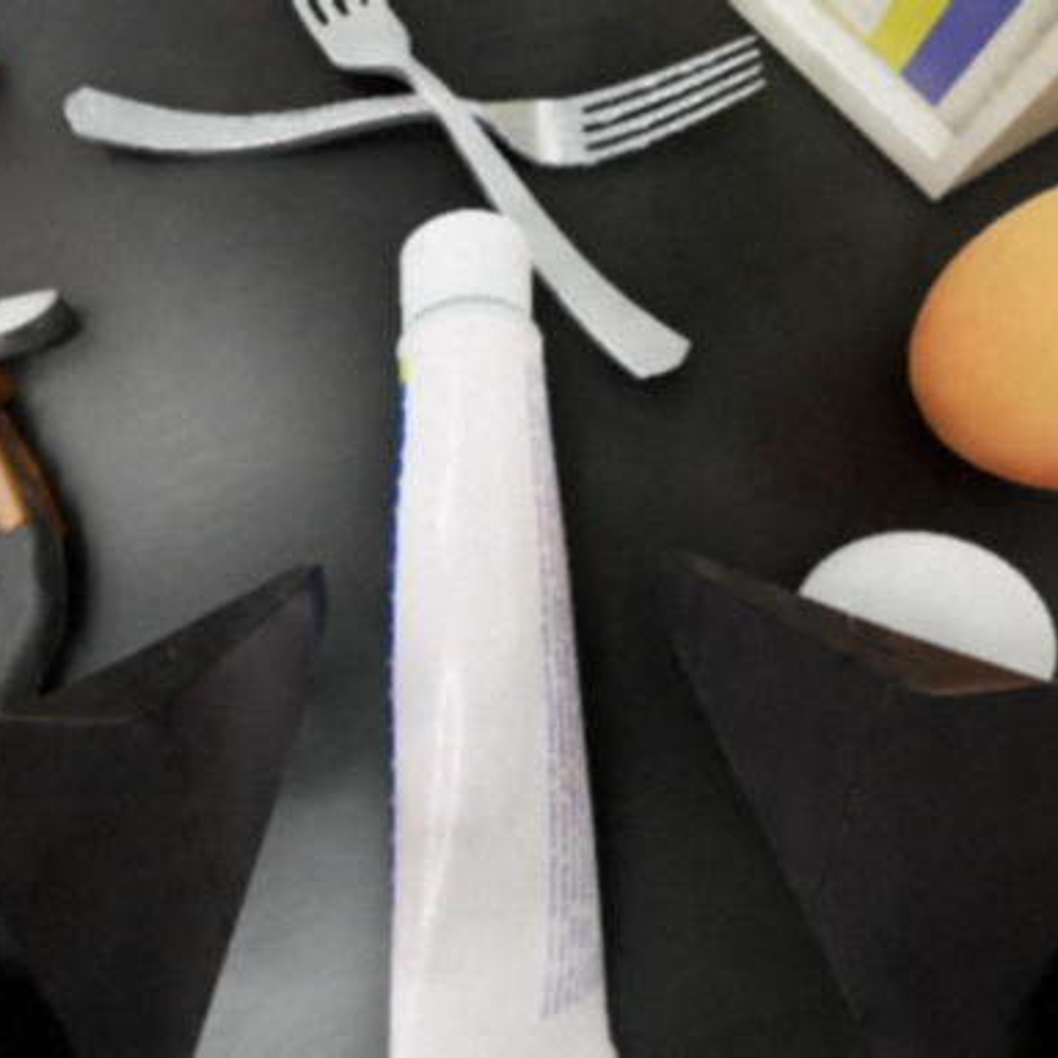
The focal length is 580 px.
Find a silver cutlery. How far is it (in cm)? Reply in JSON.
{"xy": [533, 136], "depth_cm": 16.7}
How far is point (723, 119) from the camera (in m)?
0.172
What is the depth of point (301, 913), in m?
0.118
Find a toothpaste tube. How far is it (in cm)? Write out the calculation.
Location: (508, 648)
Edges: (388, 642), (572, 631)
Span in the image = sqrt((572 - 388)^2 + (642 - 631)^2) = 184 px
Real span: about 3.4 cm
Depth = focal length * real span / span in the image = 580 * 3.4 / 184 = 10.7 cm
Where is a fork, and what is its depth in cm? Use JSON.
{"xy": [560, 274], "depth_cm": 15.4}
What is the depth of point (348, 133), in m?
0.163
